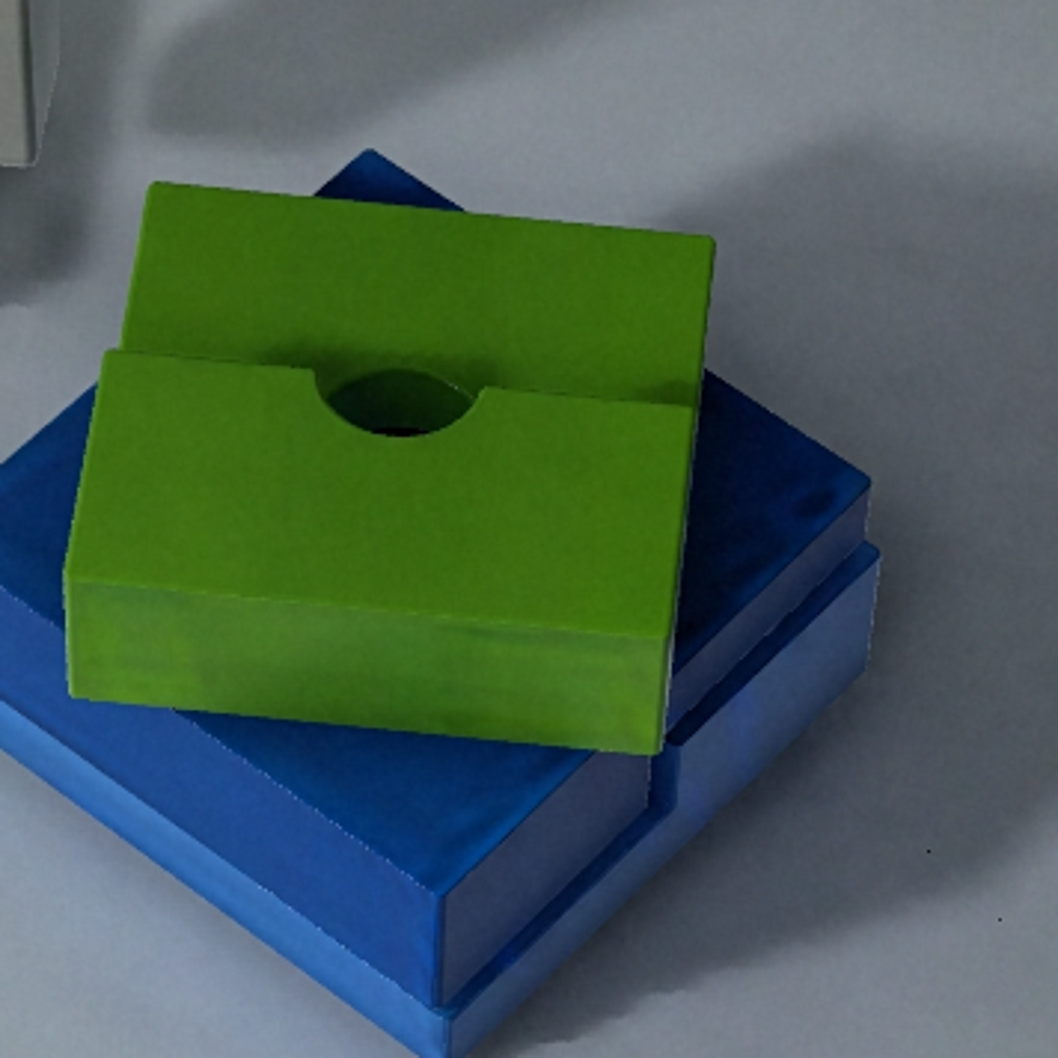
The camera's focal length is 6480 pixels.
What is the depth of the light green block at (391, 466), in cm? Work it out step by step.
Actual size ≈ 5.9 cm
Opposite edges: (89, 437), (688, 496)
Apparent size = sqrt((688 - 89)^2 + (496 - 437)^2) = 602 px
Distance = focal length * actual size / apparent size = 6480 * 5.9 / 602 = 63.5 cm
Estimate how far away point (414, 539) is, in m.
0.633
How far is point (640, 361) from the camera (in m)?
0.662
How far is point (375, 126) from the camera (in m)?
0.733
